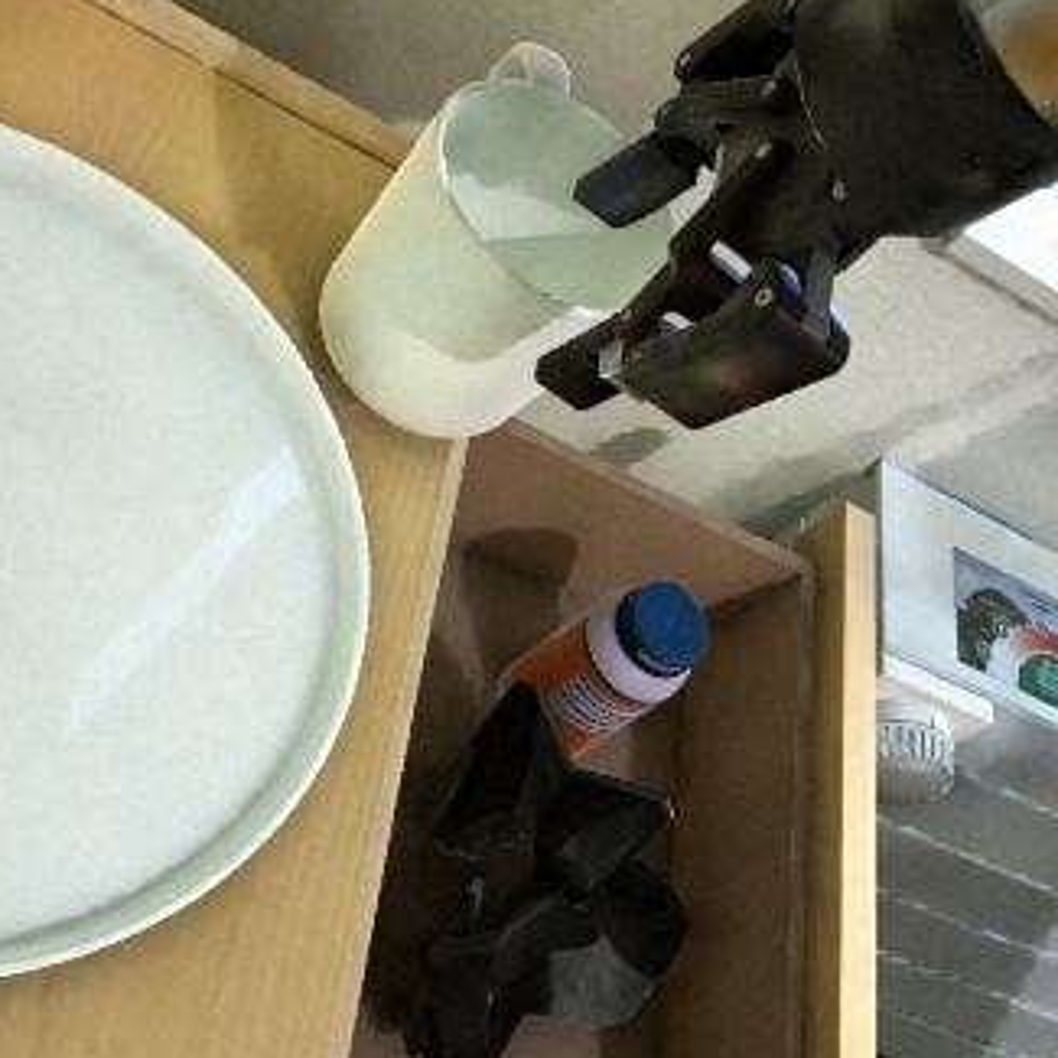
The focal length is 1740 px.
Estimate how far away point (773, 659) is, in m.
0.804
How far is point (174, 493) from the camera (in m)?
0.523
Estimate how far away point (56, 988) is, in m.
0.441
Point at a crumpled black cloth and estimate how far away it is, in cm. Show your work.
Position in the image: (519, 779)
Edges: (413, 1057), (625, 781)
Span in pixels = sqrt((625 - 413)**2 + (1057 - 781)**2) = 348 px
Actual span ~ 13.6 cm
Distance = focal length * actual span / span in pixels = 1740 * 13.6 / 348 = 68.0 cm
